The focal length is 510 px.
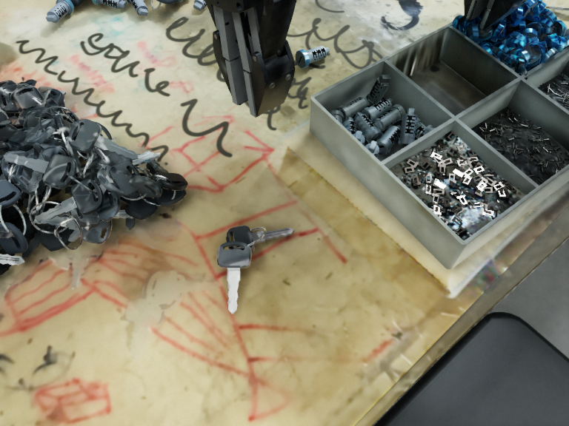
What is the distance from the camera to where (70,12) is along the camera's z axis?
537mm

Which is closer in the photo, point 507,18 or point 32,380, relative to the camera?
point 32,380

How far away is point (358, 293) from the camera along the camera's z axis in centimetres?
38.0

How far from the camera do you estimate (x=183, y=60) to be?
50.9cm

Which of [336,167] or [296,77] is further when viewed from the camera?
[296,77]

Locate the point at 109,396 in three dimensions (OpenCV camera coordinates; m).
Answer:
(-0.115, 0.120, 0.337)

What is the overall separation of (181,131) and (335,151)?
139mm

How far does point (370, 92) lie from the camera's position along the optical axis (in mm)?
476

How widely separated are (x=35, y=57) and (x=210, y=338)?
34.3 centimetres

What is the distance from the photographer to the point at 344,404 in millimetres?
338

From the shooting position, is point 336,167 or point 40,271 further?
point 336,167

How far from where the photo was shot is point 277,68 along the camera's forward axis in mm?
344

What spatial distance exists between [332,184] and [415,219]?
79 millimetres

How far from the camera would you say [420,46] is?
0.475 meters

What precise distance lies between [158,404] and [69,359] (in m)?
0.071

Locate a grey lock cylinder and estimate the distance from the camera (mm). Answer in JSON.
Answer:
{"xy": [406, 127], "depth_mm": 440}

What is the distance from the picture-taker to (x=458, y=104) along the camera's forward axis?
48.1 cm

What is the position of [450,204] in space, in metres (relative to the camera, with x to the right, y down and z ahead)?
(0.126, -0.006, 0.391)
